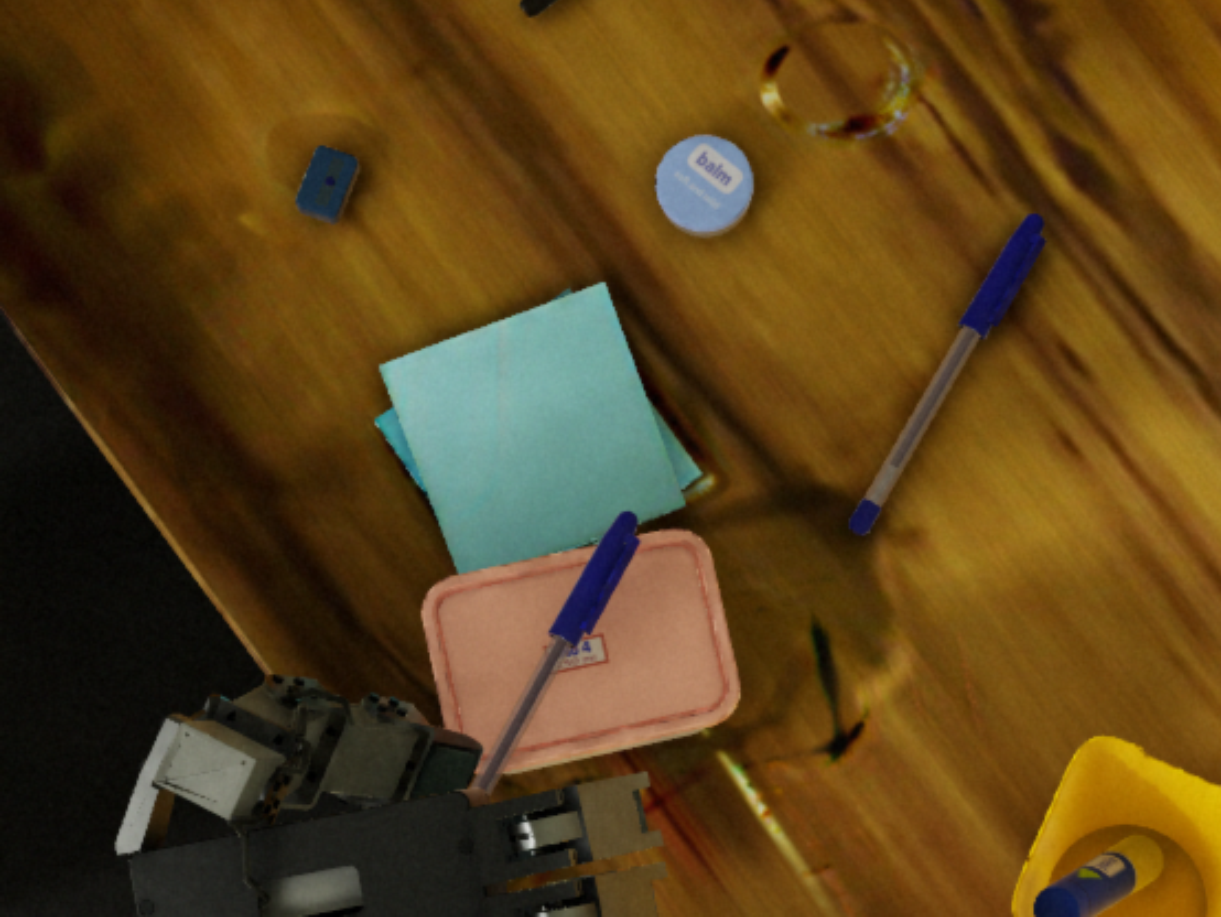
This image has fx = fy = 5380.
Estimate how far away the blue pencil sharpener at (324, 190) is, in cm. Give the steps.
Actual size ≈ 2.8 cm
Edge pixels: (314, 217), (340, 152)
Apparent size = √((340 − 314)² + (217 − 152)²) = 70 px
Depth = focal length × actual size ÷ apparent size = 5380 × 2.8 ÷ 70 = 215.2 cm
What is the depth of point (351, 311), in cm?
210.8
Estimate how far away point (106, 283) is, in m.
2.110
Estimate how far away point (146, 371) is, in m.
2.102
